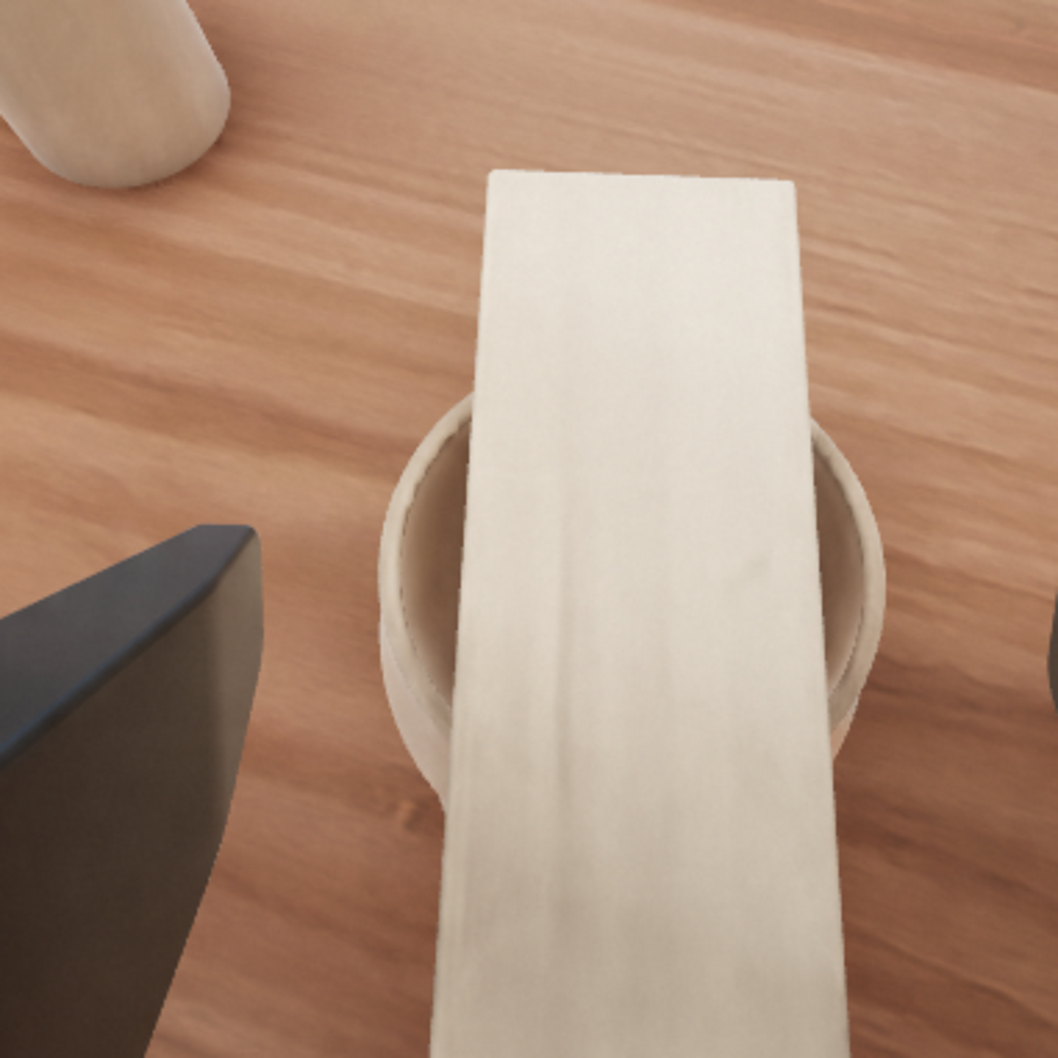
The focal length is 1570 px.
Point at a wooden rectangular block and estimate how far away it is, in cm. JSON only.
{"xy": [637, 601], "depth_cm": 12.6}
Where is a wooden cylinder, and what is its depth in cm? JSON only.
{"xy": [104, 26], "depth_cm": 20.3}
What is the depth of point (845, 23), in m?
0.26
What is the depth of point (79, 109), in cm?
21.3
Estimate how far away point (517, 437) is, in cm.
13.3
